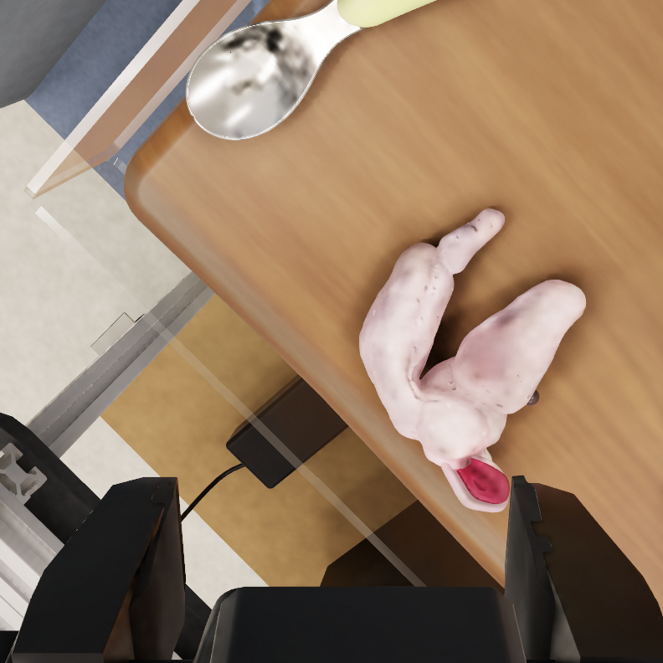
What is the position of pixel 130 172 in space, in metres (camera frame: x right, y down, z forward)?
(-0.058, -0.046, 0.292)

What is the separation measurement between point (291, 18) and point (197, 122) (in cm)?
3.7

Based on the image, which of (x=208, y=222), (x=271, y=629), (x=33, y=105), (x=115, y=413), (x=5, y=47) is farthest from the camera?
(x=115, y=413)

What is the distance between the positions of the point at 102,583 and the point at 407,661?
0.058 metres

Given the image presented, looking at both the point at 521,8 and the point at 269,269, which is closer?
the point at 521,8

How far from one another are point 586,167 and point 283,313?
0.096 metres

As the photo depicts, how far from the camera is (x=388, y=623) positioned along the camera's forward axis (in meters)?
0.090

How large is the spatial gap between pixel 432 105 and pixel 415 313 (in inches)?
2.16

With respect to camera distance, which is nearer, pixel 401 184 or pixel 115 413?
pixel 401 184

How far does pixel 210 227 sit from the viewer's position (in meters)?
0.290

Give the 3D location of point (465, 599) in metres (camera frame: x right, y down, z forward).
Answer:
(0.012, 0.025, 0.093)

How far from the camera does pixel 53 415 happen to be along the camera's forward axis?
0.451 metres

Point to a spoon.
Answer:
(266, 53)

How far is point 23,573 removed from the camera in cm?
35.3

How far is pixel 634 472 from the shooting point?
0.950 ft

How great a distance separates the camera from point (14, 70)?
0.452 m

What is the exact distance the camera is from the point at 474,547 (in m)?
0.313

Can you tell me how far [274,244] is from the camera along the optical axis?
11.32 inches
